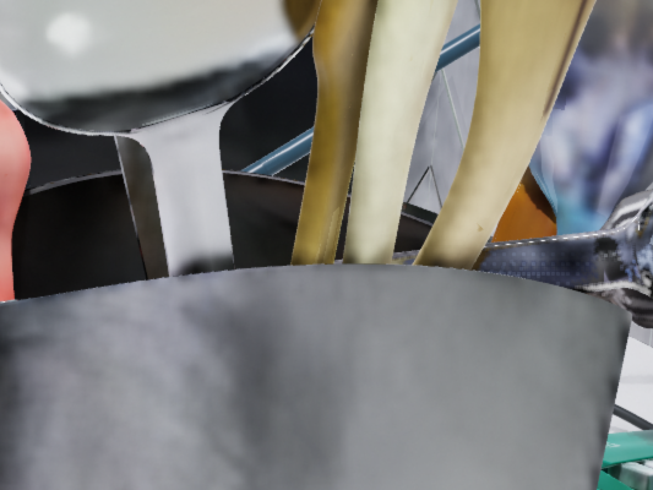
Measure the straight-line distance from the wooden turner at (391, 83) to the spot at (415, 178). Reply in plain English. roughly 1.075 metres
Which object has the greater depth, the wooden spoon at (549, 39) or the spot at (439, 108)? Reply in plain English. It would be the spot at (439, 108).
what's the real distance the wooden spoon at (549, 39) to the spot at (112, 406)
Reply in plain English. Best guess: 0.137 metres.
